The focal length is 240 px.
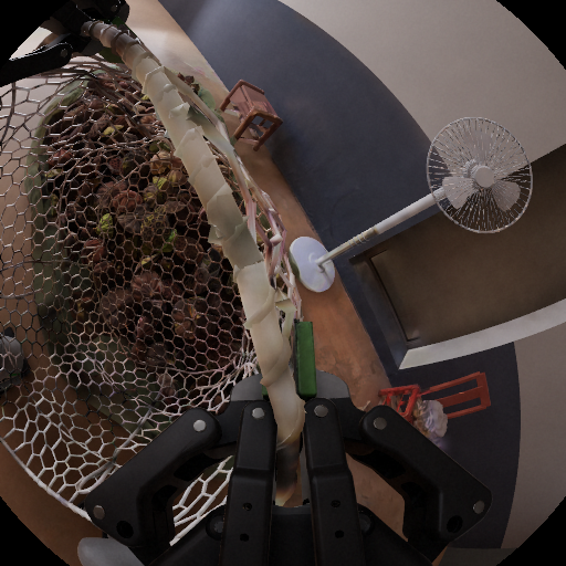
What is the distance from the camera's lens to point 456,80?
2.329 feet

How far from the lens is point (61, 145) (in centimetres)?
62.6

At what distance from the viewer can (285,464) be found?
0.222 ft

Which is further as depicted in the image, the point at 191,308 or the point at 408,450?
the point at 191,308

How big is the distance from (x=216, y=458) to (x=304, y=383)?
4.4 centimetres

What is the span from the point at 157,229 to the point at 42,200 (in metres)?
0.537

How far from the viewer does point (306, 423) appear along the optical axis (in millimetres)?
66

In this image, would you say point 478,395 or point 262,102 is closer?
point 478,395

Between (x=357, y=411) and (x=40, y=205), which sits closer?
(x=357, y=411)

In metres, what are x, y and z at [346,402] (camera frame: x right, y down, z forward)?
(0.022, 0.041, 0.075)

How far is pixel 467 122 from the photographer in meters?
0.785

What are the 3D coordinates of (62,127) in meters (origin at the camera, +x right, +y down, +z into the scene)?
(-1.060, -0.746, 0.652)

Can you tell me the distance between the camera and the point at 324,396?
0.078m

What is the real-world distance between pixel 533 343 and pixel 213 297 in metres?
1.696

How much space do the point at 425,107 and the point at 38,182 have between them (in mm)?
1800

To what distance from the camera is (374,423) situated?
0.207 ft

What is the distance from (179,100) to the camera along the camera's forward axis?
4.9 centimetres
